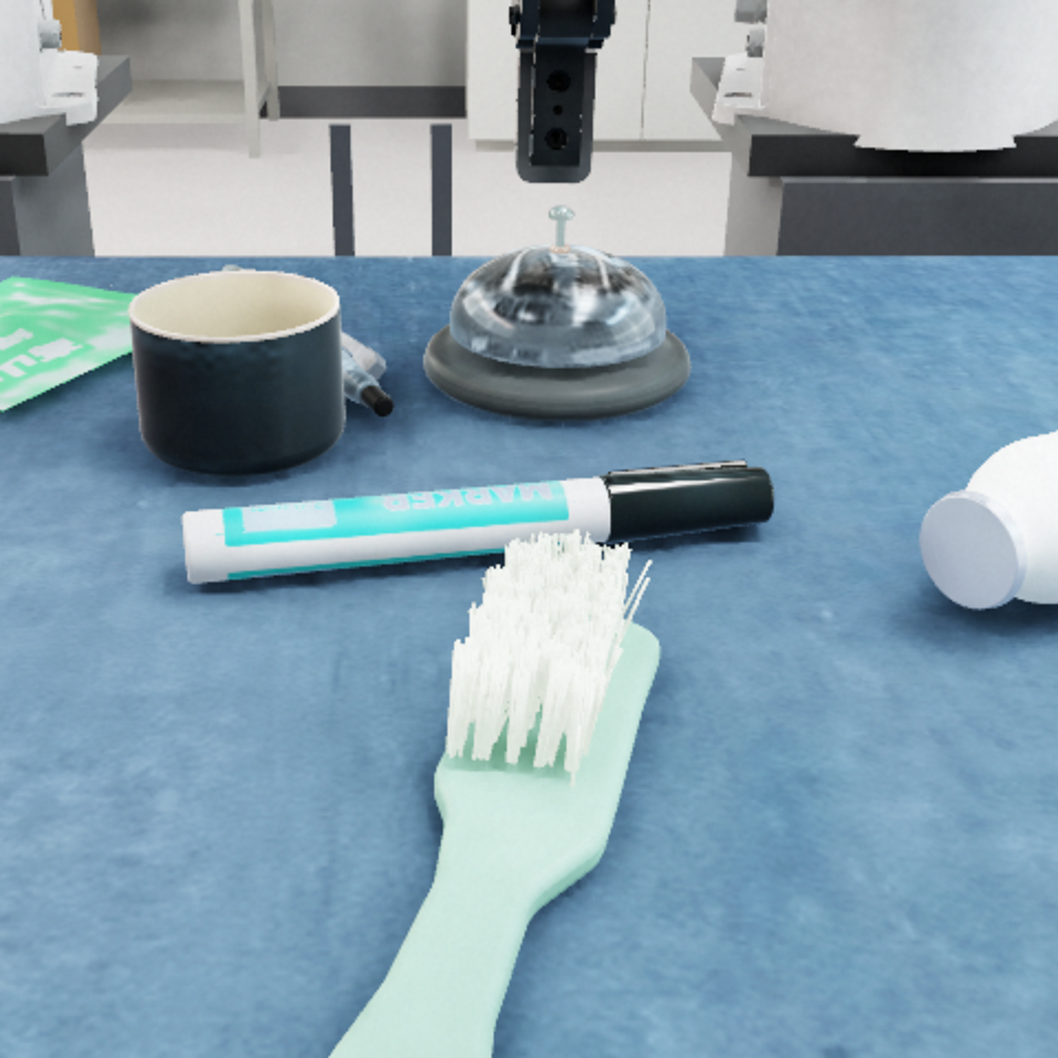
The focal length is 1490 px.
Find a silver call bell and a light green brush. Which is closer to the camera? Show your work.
Silver call bell: at (527, 349), depth ≈ 43.5 cm
Light green brush: at (547, 629), depth ≈ 28.4 cm
Compare the depths: 28.4 < 43.5
Closer: light green brush
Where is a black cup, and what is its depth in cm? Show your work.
Position in the image: (241, 413)
Endpoints: (134, 378), (343, 368)
Apparent size = √((343 - 134)² + (378 - 368)²) = 209 px
Physical size ≈ 5.6 cm
Depth = focal length × physical size / apparent size = 1490 × 5.6 / 209 = 39.9 cm
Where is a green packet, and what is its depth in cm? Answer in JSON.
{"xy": [20, 325], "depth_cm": 48.9}
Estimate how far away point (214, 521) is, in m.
0.345
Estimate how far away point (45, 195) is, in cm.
75.2
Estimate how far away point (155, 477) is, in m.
0.405
